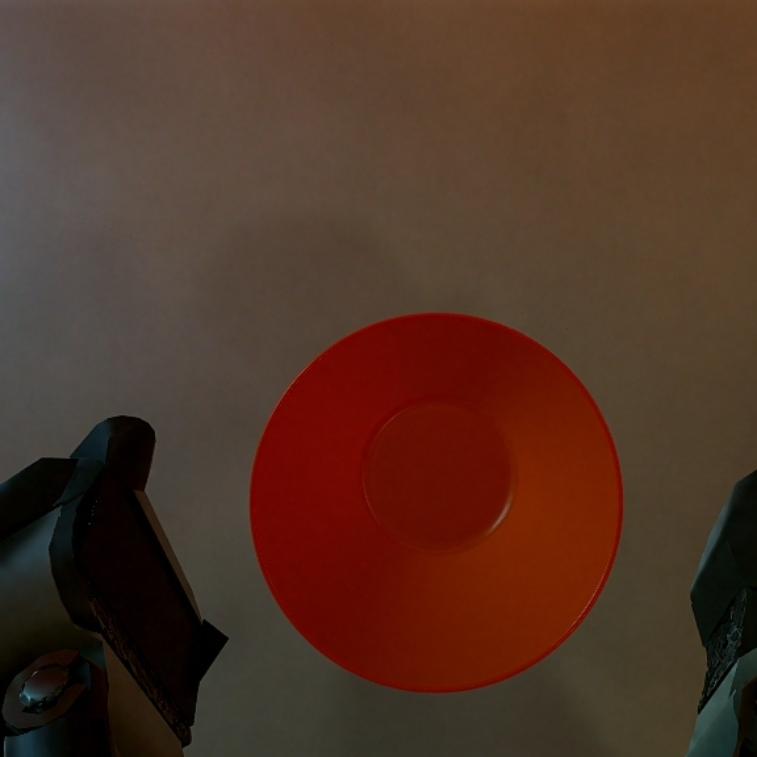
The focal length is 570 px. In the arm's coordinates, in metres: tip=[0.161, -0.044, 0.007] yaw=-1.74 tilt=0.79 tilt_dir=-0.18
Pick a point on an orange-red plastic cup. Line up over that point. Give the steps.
Orange-red plastic cup: pixel (493, 548)
Where the gripper would land: (445, 450)
Gap right in the picture ≈ 0.015 m
Gap up in the picture ≈ -0.032 m
Picture right, in the arm's axes = (cos(yaw), sin(yaw)) = (cos(-1.74), sin(-1.74)) = (-0.168, -0.986)
Picture up, in the arm's axes = (-sin(yaw), cos(yaw)) = (0.986, -0.168)
Move = gap right × picture right + gap up × picture up = 0.015 × (-0.168, -0.986) + (-0.032) × (0.986, -0.168) = (-0.034, -0.009) m
Goal = tip + move = (0.161, -0.044) + (-0.034, -0.009) = (0.127, -0.053) m
Length of the move = √((-0.034)² + (-0.009)²) = 0.035 m
Lined up already (within 0.02 m)? 0.035 ≥ 0.02, so no
